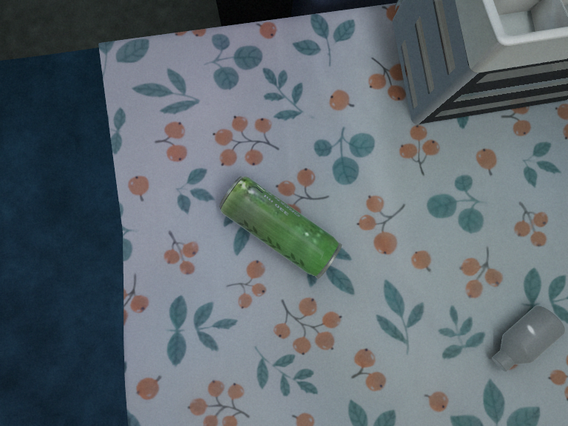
In camera coordinates, the green drink can seen at x=255, y=220 has a depth of 58.9 centimeters.
The bottle seen at x=516, y=342 lies at roughly 60.0 centimeters from the camera.
From the lens, point x=240, y=143 is about 64.8 centimeters away.
The distance from the camera to point x=112, y=418 is 61.9 centimeters.
